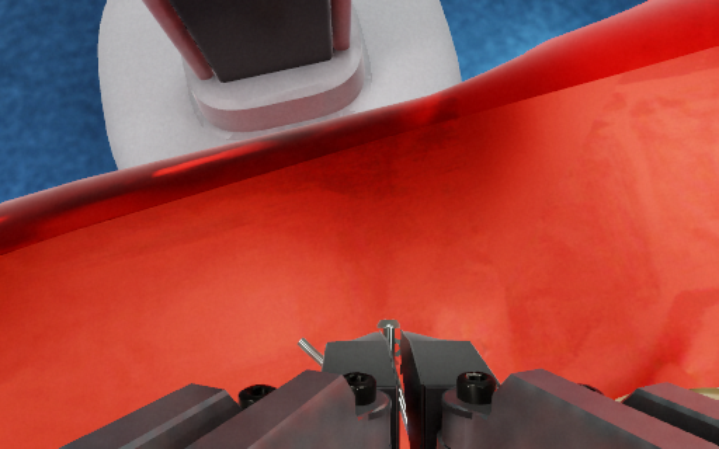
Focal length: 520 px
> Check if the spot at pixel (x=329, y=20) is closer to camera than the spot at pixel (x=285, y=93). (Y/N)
Y
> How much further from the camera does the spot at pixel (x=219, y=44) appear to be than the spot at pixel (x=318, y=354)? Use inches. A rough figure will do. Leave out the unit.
16
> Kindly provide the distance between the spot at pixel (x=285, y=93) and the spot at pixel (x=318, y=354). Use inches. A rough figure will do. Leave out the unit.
22
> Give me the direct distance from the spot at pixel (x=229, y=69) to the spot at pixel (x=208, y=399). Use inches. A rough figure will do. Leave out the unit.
25
